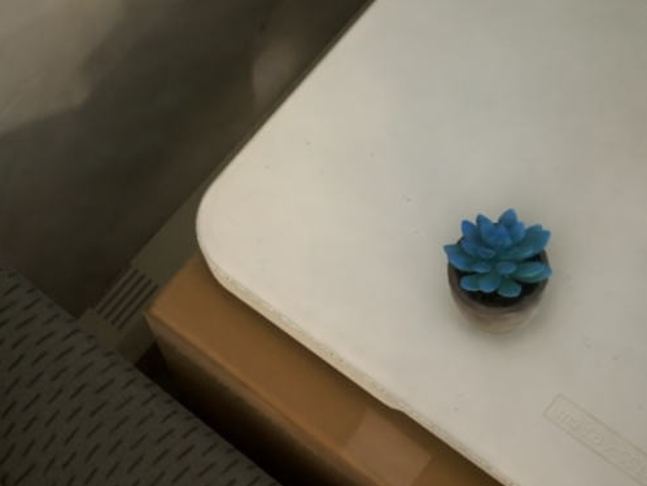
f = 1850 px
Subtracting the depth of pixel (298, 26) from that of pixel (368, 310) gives -0.54m.
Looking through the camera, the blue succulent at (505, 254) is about 1.08m away.
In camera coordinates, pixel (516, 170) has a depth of 1.19m.
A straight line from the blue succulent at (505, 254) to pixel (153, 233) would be 0.67m long.
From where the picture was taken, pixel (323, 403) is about 1.17m away.
